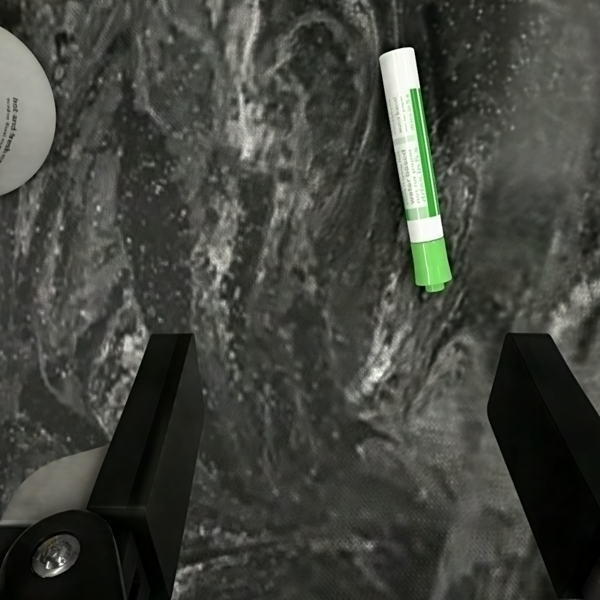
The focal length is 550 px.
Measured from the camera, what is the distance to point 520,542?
0.33 metres

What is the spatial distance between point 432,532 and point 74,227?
26.9 cm

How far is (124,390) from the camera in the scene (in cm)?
30.6

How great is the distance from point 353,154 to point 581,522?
0.24 m

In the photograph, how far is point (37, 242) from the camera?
28.9 cm

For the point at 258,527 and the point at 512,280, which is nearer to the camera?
the point at 512,280

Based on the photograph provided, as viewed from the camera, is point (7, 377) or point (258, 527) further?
point (258, 527)

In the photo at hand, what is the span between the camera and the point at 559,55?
0.28 meters

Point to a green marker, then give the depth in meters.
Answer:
[406, 110], 0.263 meters

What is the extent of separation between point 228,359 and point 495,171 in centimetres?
17.5

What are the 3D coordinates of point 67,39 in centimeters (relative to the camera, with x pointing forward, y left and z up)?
(27.0, 11.5, 12.9)

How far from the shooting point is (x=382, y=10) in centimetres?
27.0

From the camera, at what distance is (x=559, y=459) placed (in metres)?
0.08

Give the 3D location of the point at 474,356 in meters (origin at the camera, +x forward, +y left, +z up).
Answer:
(0.306, -0.098, -0.032)

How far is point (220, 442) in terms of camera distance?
0.31m

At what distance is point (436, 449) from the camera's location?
0.32 meters

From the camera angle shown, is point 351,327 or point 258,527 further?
point 258,527

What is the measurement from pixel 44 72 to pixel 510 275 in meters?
0.26
